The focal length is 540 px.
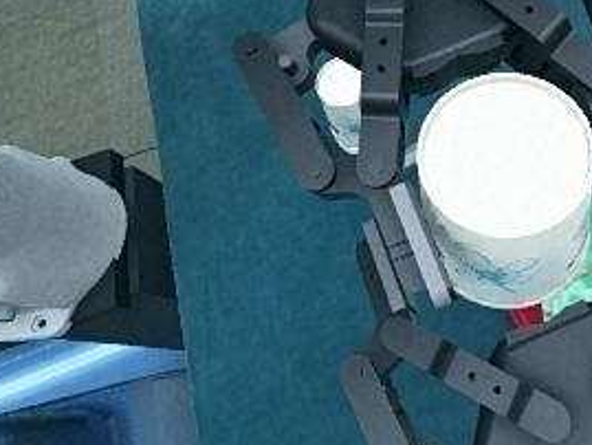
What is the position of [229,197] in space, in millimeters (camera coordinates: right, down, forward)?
(-62, -31, 597)

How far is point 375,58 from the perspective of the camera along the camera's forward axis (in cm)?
16.2

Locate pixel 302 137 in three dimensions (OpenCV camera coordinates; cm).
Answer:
(0.3, -2.7, 17.1)

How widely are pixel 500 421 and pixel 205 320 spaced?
416 mm

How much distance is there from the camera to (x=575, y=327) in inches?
7.00

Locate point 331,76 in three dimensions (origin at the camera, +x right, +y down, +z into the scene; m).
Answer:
(0.034, -0.135, 0.487)

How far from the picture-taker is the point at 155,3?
0.711 m

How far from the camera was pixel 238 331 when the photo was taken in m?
0.555

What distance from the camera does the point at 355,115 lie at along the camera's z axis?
1.588ft

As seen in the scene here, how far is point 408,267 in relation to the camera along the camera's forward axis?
0.533ft

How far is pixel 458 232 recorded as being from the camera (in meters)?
0.154

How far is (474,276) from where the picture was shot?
188mm

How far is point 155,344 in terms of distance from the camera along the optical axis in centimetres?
85.6
